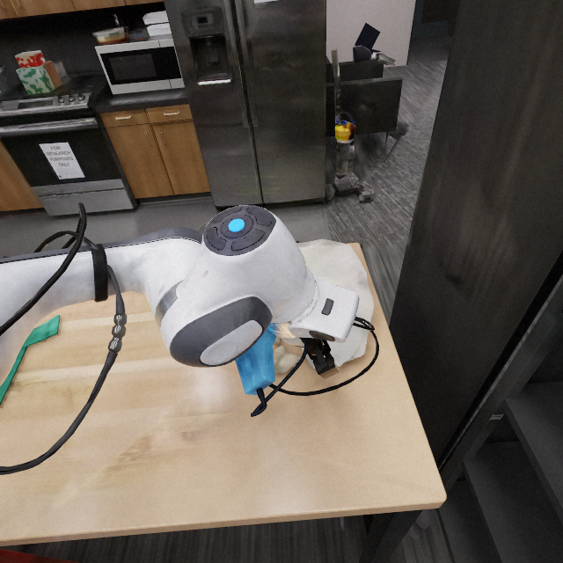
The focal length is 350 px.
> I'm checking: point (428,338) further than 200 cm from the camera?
no
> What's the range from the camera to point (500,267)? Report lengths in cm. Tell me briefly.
It's 74.7 cm away.
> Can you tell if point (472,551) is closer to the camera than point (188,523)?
no
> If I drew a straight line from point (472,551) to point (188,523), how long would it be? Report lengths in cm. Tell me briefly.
About 122.9 cm.
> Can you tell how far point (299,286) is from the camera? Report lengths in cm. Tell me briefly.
About 37.9 cm from the camera.
